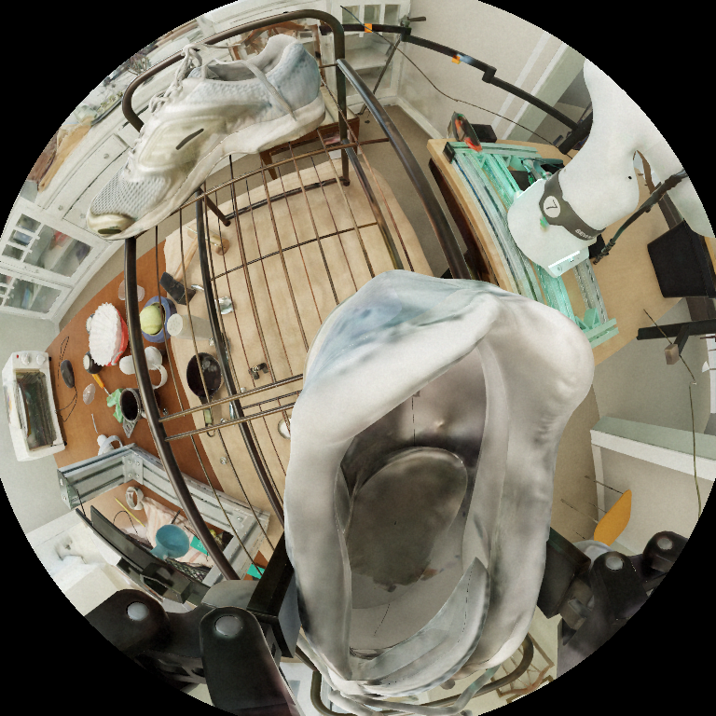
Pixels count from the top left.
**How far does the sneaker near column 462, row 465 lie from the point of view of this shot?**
Approximately 9.4cm.

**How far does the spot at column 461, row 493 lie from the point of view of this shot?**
Approximately 9.8cm.

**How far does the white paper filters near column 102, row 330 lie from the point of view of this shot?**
Approximately 45.2cm.

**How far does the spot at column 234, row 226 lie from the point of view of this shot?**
Approximately 49.6cm.

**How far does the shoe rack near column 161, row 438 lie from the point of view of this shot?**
Approximately 17.4cm.

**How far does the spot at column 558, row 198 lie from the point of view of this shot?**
Approximately 24.3cm.

